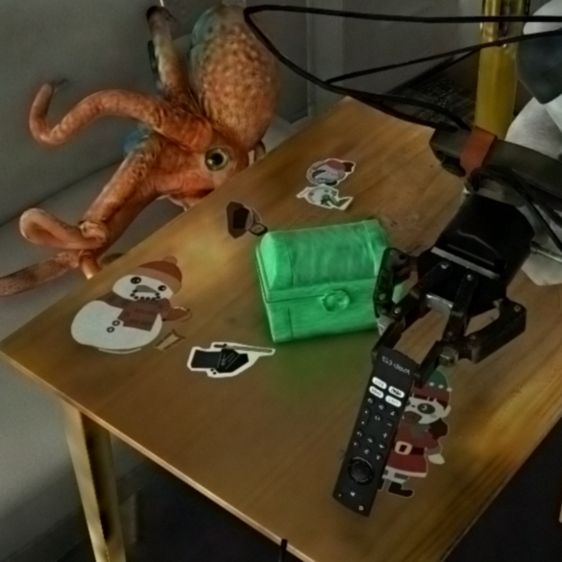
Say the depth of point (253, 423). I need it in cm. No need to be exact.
Its depth is about 102 cm.
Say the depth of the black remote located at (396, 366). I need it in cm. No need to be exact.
Its depth is about 86 cm.
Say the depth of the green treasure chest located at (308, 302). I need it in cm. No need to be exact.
Its depth is about 107 cm.
